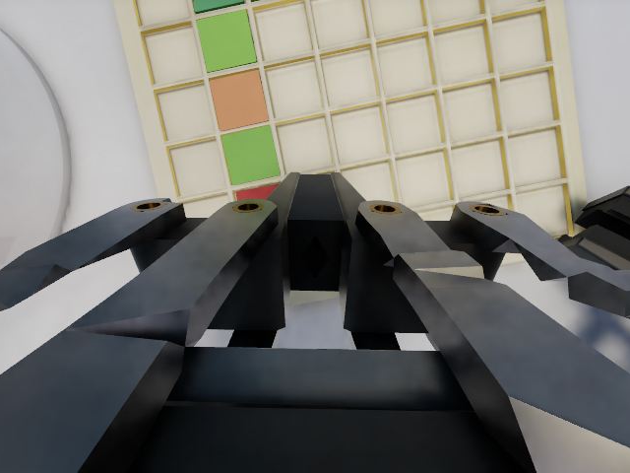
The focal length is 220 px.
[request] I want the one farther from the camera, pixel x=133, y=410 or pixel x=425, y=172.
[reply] Looks like pixel x=425, y=172.
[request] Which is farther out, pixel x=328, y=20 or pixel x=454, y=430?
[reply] That's pixel x=328, y=20.
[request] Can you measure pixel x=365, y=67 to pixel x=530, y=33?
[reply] About 8.5 cm.
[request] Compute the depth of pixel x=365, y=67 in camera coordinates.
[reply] Close to 11.7 cm.
